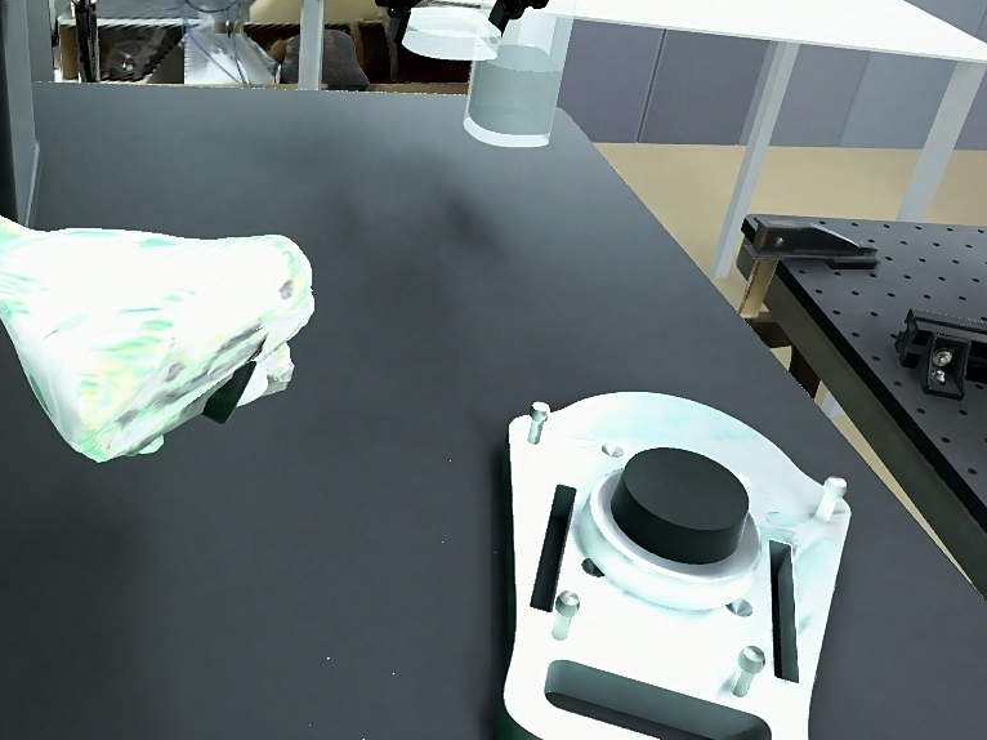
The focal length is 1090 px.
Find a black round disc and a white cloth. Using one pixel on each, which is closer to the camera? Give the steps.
Black round disc: pixel (696, 517), depth ≈ 51.5 cm
White cloth: pixel (107, 352), depth ≈ 37.8 cm
Comparison: 37.8 < 51.5
Closer to the camera: white cloth
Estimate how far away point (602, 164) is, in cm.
103.0
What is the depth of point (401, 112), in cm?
109.4
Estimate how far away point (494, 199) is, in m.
0.942
